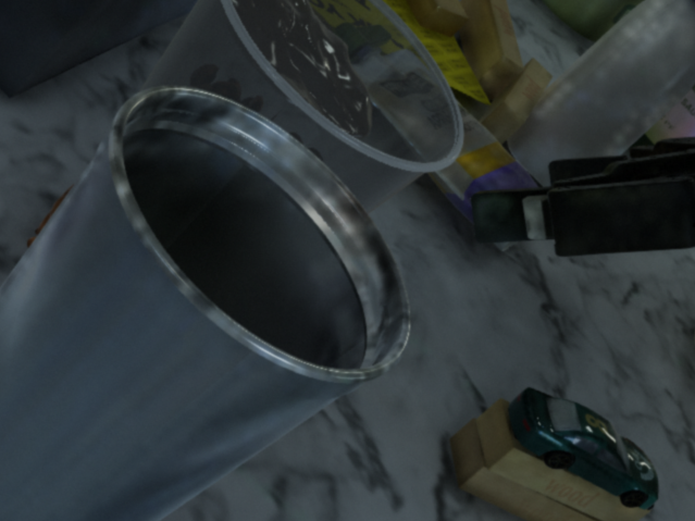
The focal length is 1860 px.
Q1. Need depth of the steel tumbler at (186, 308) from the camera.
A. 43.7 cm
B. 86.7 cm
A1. A

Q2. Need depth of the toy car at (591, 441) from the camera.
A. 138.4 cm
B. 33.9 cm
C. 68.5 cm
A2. C

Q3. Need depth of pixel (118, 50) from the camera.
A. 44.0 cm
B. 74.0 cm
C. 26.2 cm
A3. B

